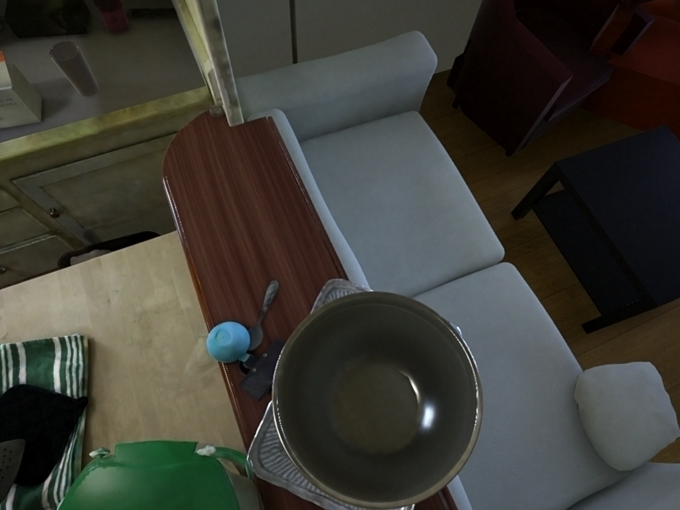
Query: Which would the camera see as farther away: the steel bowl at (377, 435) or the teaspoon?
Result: Seen from the camera, of the steel bowl at (377, 435) and the teaspoon the further one is the teaspoon.
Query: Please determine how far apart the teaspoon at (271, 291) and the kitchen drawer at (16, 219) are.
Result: Straight-line distance, the teaspoon at (271, 291) to the kitchen drawer at (16, 219): 1045mm.
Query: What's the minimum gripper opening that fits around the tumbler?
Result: The width across the tumbler works out to 67mm.
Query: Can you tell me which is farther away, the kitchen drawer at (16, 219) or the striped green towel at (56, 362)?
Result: In this photo, of the kitchen drawer at (16, 219) and the striped green towel at (56, 362), the more distant one is the kitchen drawer.
